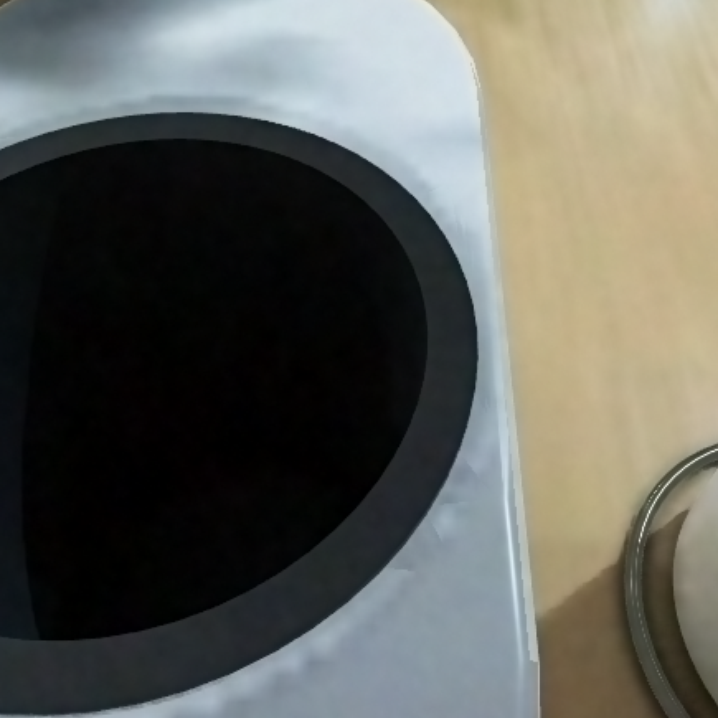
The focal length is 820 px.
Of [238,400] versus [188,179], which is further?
[238,400]

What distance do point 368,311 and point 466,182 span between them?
0.040 m

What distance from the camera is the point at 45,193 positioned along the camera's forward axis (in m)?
0.185

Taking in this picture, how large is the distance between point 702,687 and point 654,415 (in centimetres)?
12.4

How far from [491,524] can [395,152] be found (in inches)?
3.60

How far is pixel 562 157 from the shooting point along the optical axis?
1.663 feet

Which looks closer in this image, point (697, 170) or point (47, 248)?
point (47, 248)

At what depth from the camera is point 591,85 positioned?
54.8 centimetres

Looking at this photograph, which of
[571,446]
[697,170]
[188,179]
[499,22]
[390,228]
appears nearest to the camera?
[390,228]

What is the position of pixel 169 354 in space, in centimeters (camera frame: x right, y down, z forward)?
(-5.4, -0.2, 24.4)

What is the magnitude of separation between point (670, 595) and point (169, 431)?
0.224 meters

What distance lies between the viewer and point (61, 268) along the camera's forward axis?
0.664 ft

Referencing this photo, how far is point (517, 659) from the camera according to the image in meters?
0.121

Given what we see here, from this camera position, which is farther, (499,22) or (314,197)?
(499,22)

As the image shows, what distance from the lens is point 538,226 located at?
47.4 cm

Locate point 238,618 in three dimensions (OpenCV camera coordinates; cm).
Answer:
(-1.7, 3.7, 12.4)

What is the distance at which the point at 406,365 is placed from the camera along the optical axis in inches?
7.29

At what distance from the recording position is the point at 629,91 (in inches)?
21.40

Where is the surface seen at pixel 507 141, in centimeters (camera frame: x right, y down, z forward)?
(9.7, -14.2, 51.7)

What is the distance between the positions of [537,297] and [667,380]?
0.267 ft

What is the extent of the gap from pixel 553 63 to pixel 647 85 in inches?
2.69

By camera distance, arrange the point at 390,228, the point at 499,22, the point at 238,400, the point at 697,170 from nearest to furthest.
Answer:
the point at 390,228 < the point at 238,400 < the point at 697,170 < the point at 499,22

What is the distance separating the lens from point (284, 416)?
0.273 meters
